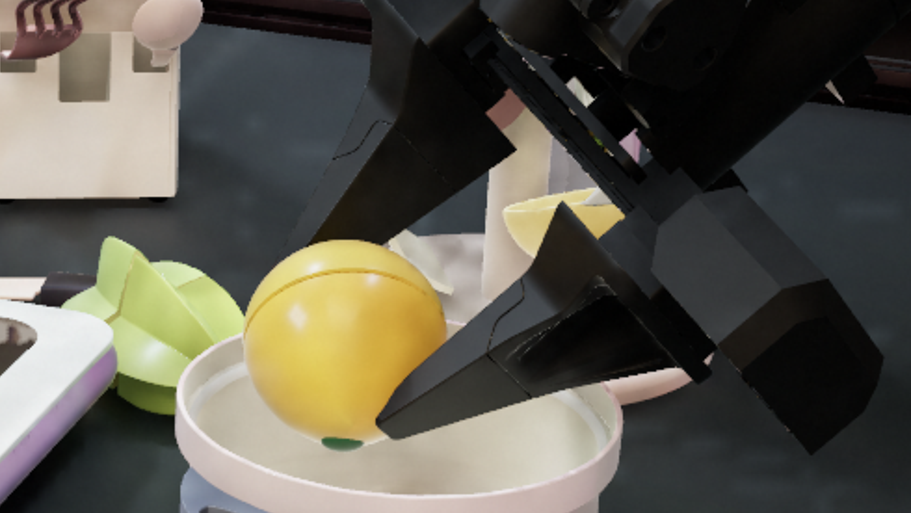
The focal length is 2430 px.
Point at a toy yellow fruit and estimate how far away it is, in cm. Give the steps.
Location: (352, 298)
Edges: (283, 423), (391, 251)
Size in the image = √((391 - 283)² + (423 - 251)²) = 203 px
Physical size ≈ 5.0 cm
Depth = focal length × physical size / size in the image = 2430 × 5.0 / 203 = 59.9 cm
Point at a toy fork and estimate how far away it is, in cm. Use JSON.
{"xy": [30, 45], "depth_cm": 84.9}
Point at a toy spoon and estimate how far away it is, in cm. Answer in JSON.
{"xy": [168, 28], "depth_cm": 85.0}
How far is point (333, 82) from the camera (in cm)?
106.7
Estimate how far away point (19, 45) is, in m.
0.849
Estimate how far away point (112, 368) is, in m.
0.713
